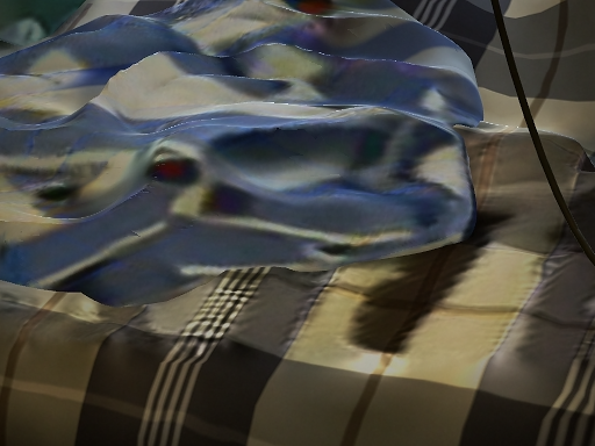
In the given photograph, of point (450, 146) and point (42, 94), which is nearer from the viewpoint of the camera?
point (450, 146)

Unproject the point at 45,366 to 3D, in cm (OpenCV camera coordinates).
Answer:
(-21.2, 12.1, 106.2)

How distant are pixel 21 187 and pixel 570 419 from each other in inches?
23.62

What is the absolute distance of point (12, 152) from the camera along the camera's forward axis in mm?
1259

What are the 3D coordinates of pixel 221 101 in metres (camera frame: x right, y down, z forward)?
(-0.077, -0.123, 1.277)

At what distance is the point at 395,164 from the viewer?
1.127 m

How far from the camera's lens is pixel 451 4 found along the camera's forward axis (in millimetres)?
1409

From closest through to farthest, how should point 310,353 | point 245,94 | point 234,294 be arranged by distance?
1. point 310,353
2. point 234,294
3. point 245,94

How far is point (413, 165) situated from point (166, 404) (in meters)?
0.308

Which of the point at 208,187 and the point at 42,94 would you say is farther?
the point at 42,94

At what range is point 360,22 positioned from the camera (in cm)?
132.6

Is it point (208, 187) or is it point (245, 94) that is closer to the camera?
point (208, 187)

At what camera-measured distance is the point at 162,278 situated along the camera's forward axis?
110.1 centimetres

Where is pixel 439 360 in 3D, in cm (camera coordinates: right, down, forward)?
(10.9, 10.5, 96.3)

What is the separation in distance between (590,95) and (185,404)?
520 millimetres

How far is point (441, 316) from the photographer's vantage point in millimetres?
1004

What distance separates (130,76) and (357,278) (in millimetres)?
396

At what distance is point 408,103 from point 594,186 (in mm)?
221

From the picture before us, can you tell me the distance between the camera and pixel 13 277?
114.0 centimetres

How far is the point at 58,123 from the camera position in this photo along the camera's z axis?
126.7 centimetres

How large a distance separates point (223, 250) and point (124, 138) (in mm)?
178

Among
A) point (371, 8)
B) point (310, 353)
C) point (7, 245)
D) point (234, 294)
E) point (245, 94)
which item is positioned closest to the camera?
point (310, 353)

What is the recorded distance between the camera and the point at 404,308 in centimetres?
101.8
